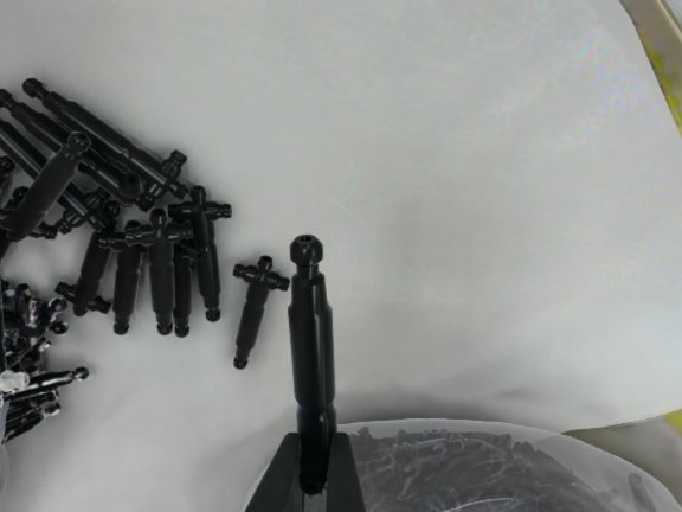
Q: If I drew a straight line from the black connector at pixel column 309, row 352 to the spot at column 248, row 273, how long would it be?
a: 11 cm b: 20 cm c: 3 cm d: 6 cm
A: a
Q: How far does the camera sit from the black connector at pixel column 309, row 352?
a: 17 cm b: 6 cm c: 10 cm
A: c
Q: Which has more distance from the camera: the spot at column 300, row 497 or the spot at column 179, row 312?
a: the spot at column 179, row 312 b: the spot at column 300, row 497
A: a
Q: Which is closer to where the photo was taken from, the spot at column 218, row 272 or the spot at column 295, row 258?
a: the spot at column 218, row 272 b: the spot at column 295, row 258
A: b
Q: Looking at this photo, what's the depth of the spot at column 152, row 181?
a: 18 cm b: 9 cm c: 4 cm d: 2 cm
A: a
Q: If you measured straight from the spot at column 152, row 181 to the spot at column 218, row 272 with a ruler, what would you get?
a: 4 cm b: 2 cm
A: a
